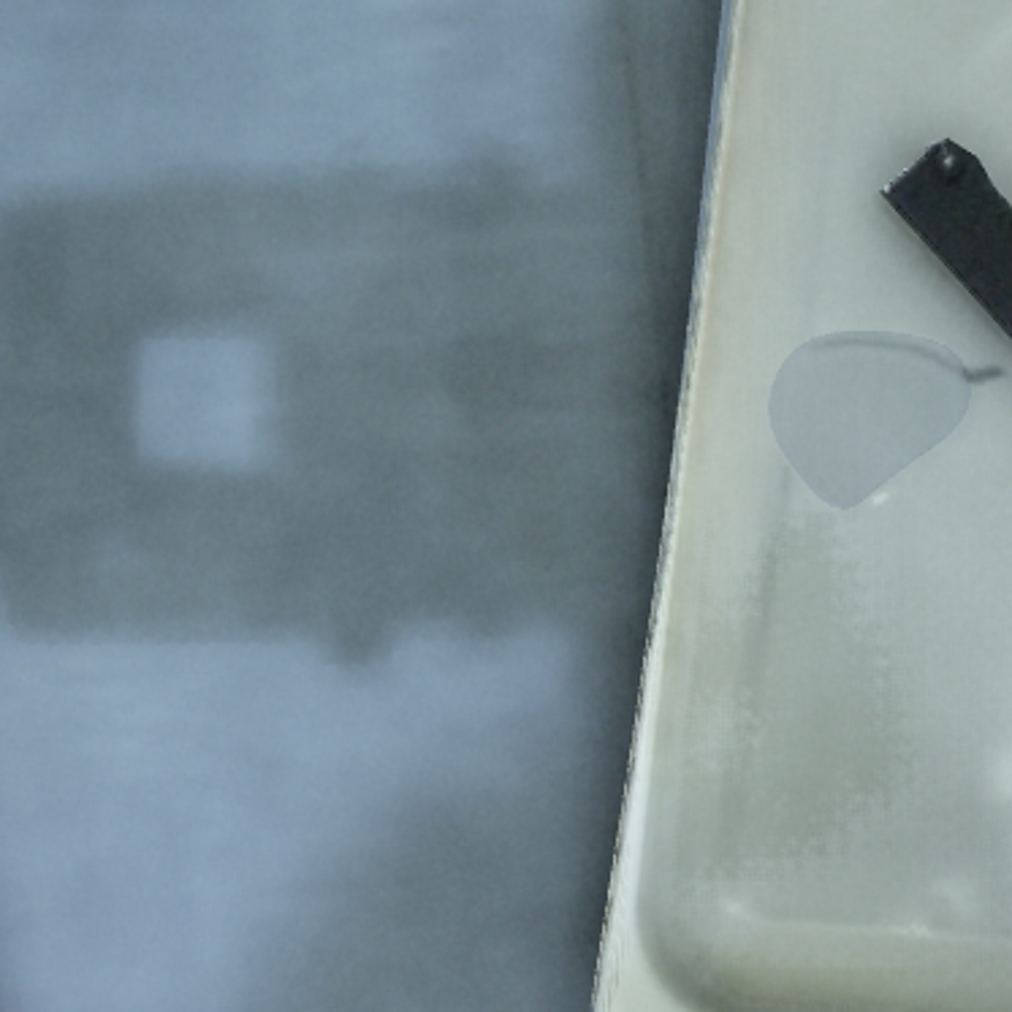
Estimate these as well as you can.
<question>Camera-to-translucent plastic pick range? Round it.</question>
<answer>Around 19 cm.</answer>
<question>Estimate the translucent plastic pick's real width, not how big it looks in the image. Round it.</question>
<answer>Probably around 2 cm.</answer>
